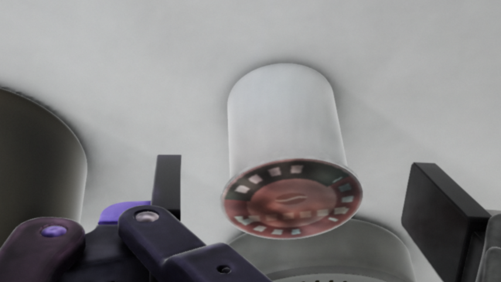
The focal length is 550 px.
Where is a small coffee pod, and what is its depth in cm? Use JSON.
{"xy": [282, 152], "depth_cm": 16.6}
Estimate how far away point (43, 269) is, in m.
0.098
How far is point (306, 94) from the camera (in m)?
0.184
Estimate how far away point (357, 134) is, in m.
0.223
